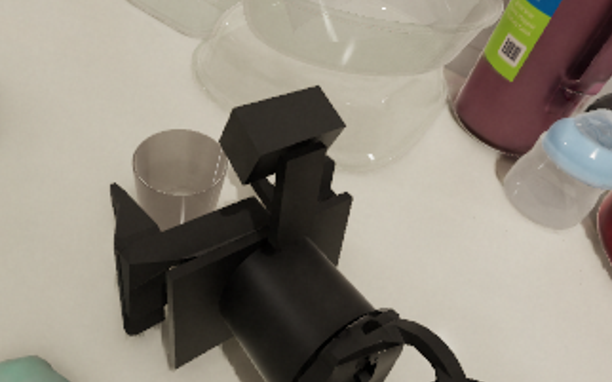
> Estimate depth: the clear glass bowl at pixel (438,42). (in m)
around 0.359 m
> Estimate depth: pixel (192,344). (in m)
around 0.246 m
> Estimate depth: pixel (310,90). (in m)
around 0.198 m
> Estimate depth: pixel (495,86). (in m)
around 0.428 m
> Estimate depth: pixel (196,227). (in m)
around 0.233 m
